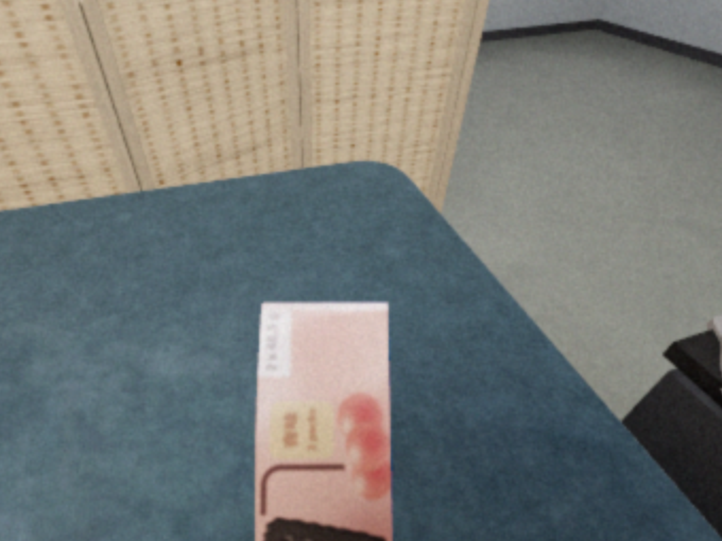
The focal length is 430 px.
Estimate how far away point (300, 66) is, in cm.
114.2
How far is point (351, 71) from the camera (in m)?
1.198
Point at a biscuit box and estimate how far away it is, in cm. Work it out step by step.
Location: (313, 368)
Endpoints: (255, 454), (390, 454)
Apparent size = 390 - 255 = 135 px
True size ~ 4.9 cm
Depth = focal length * true size / apparent size = 430 * 4.9 / 135 = 15.6 cm
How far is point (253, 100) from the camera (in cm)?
111.8
